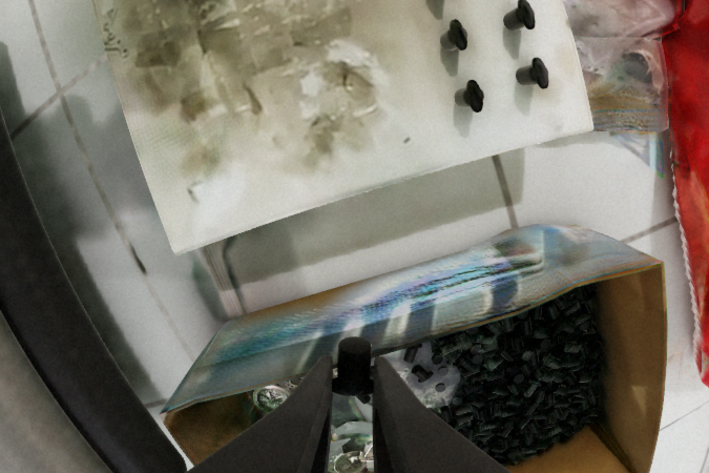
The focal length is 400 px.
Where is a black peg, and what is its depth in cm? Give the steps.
Position in the image: (360, 381)
Edge pixels: (352, 336), (352, 397)
Apparent size = 397 - 336 = 61 px
True size ≈ 1.7 cm
Distance from the camera = focal length · true size / apparent size = 400 · 1.7 / 61 = 11.1 cm
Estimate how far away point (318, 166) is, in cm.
18.4
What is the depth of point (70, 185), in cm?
28.8
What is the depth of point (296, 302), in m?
0.32
